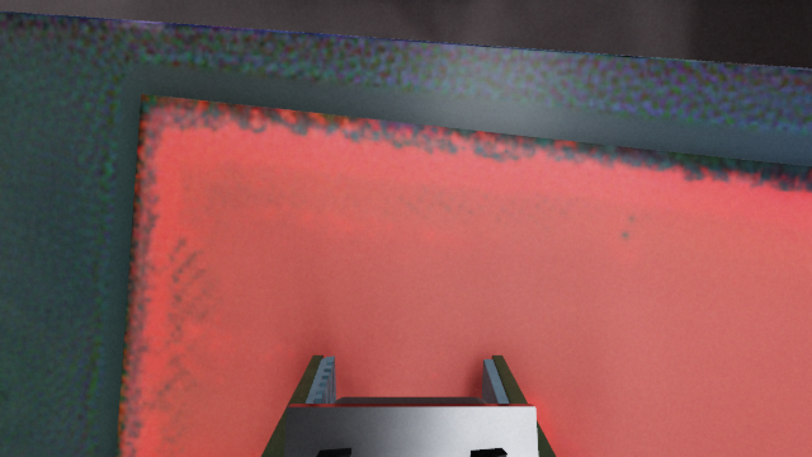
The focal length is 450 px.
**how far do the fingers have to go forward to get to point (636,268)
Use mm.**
15 mm

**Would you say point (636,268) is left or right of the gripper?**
Right

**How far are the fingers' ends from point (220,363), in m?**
0.066 m

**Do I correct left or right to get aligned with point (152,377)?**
Left

